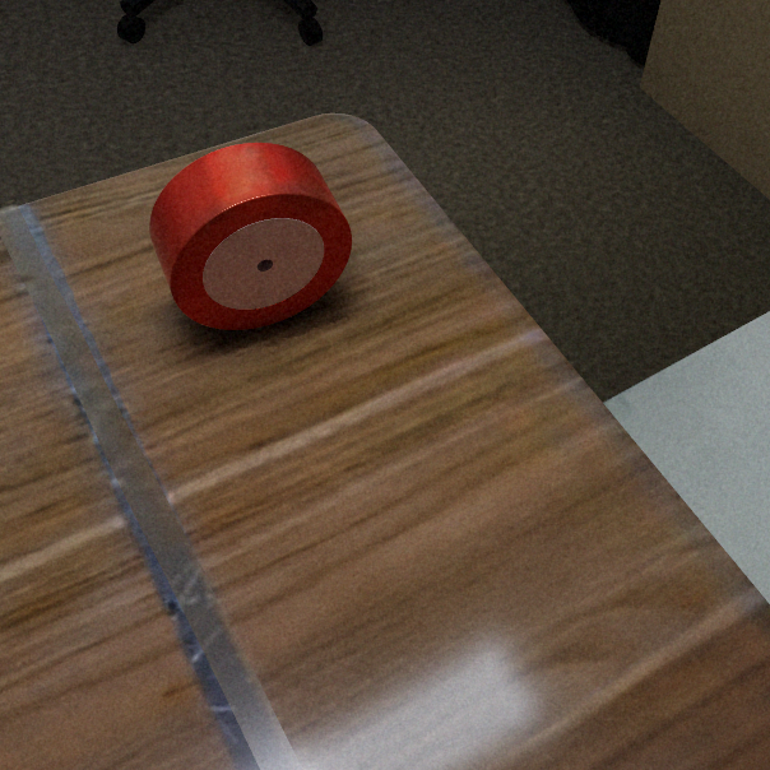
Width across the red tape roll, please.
8.8 centimeters
